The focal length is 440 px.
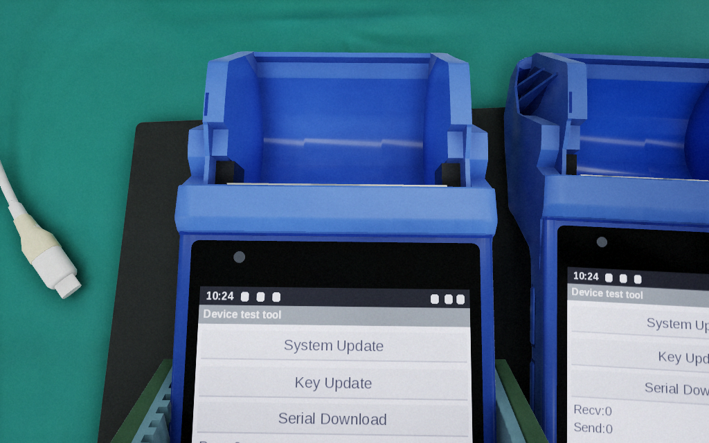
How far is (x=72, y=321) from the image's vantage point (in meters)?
0.17

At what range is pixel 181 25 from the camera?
0.22m

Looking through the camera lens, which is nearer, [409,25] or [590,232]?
[590,232]

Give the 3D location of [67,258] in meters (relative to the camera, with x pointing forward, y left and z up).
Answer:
(0.177, 0.115, -0.015)

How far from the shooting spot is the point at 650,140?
0.560 ft

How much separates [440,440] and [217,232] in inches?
2.98

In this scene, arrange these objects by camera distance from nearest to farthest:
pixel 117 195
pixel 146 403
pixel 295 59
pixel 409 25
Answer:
pixel 146 403, pixel 295 59, pixel 117 195, pixel 409 25

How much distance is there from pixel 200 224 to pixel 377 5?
0.16m

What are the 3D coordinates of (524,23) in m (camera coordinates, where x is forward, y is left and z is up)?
(0.214, -0.082, 0.096)

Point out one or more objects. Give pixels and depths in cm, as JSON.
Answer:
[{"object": "white usb cable", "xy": [43, 247], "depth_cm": 17.5}]

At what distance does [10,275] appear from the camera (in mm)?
181

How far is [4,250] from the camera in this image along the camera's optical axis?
18.4 centimetres

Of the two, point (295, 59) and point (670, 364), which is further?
point (295, 59)

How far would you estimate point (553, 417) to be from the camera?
12.1 cm

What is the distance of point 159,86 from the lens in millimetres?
206

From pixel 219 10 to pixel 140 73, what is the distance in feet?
0.16

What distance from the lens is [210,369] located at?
0.362ft

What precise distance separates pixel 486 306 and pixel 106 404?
0.14 metres
